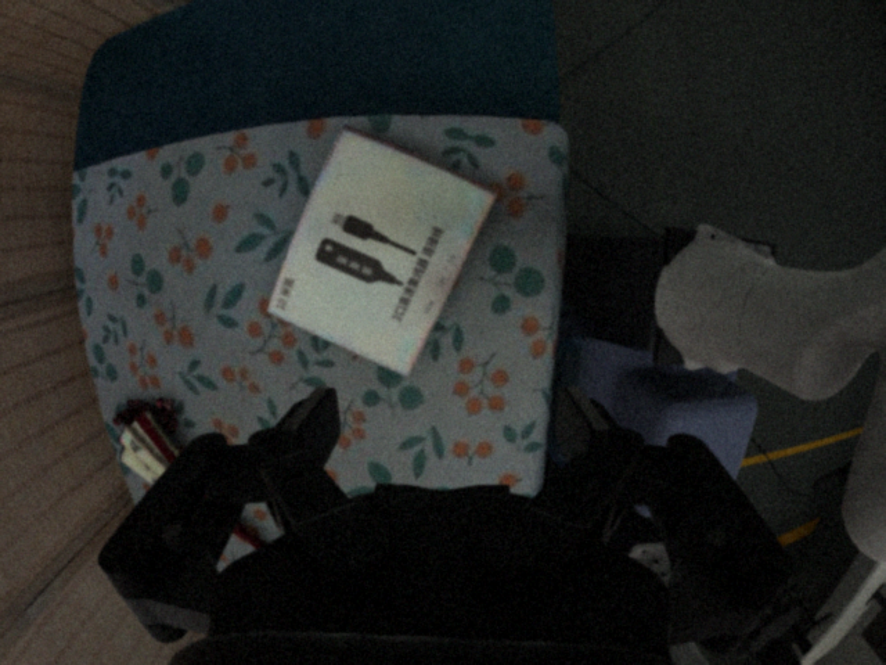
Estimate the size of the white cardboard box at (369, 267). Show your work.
Real size ≈ 20.6 cm
Edges: (333, 344), (422, 155)
Size in pixels = sqrt((422 - 333)^2 + (344 - 155)^2) = 209 px
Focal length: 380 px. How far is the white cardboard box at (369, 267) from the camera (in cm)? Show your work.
Depth = focal length * real size / size in pixels = 380 * 20.6 / 209 = 37.5 cm
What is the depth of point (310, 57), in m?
0.347
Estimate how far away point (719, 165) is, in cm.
104.2
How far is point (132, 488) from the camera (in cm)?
49.8
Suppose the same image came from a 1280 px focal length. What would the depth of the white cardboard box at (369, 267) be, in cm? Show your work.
Depth = focal length * real size / size in pixels = 1280 * 20.6 / 209 = 126.2 cm
